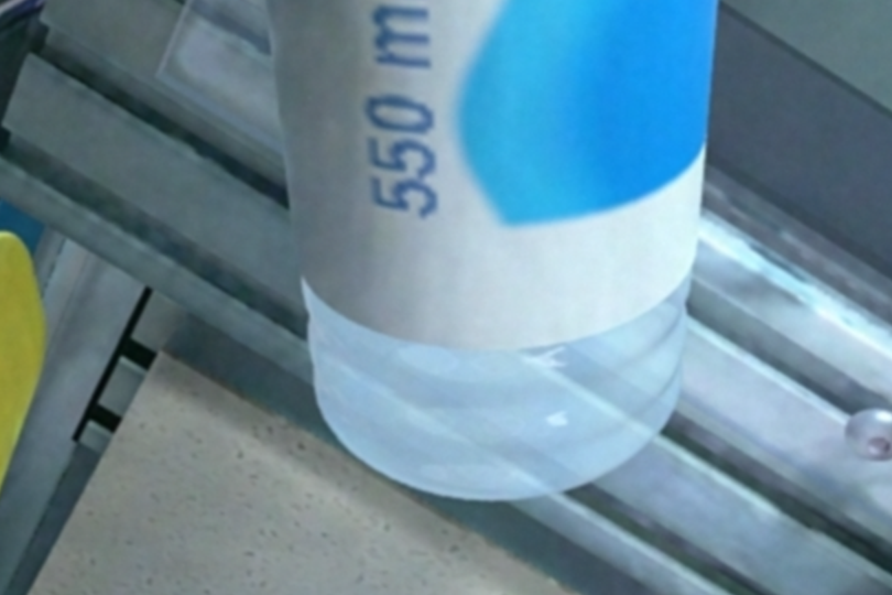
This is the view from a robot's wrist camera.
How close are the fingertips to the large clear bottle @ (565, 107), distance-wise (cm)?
About 3.4cm from the large clear bottle @ (565, 107).
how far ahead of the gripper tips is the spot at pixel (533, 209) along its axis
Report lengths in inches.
Around 1.3in to go.
